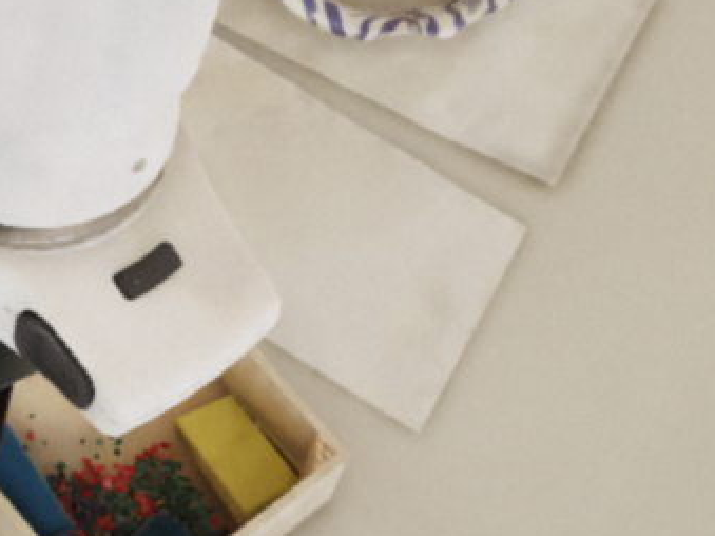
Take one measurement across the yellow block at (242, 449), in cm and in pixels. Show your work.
Real size ≈ 3.2 cm
Endpoints: (204, 476), (263, 435)
Apparent size = √((263 - 204)² + (476 - 435)²) = 72 px
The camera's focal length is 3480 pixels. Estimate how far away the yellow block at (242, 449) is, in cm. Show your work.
Distance = focal length × real size / apparent size = 3480 × 3.2 / 72 = 154.7 cm
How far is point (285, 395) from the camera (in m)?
1.490
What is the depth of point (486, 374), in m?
1.568
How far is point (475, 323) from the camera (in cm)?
157.4
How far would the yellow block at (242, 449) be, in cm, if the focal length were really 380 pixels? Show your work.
Distance = focal length × real size / apparent size = 380 × 3.2 / 72 = 16.9 cm
